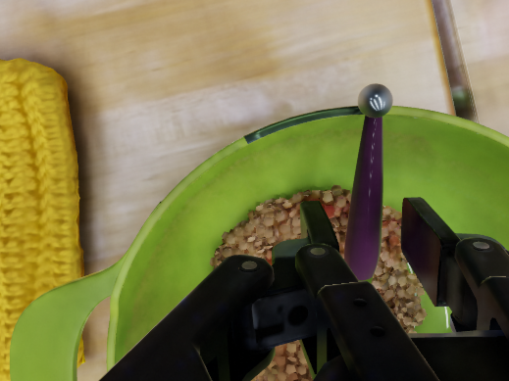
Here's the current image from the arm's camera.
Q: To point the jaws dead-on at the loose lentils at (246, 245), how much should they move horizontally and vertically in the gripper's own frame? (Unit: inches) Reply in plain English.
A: Move the gripper 1.7 inches to the left and 1.4 inches down.
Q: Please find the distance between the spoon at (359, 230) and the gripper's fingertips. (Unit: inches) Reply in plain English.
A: The spoon is 0.4 inches away.
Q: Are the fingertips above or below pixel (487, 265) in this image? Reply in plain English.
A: The fingertips appear above pixel (487, 265) in the image.
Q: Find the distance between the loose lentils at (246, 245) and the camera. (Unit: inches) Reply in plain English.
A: Its depth is about 8.8 inches.
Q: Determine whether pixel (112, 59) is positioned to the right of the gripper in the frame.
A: no
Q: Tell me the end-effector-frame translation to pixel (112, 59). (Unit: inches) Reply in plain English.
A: Measured from the fingertips in the gripper frame, pixel (112, 59) lies 4.6 inches to the left, 2.1 inches up and 3.7 inches forward.
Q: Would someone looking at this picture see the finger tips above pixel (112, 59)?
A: No.
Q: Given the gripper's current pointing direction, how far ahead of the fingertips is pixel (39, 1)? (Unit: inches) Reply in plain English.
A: Around 4.1 inches forward.
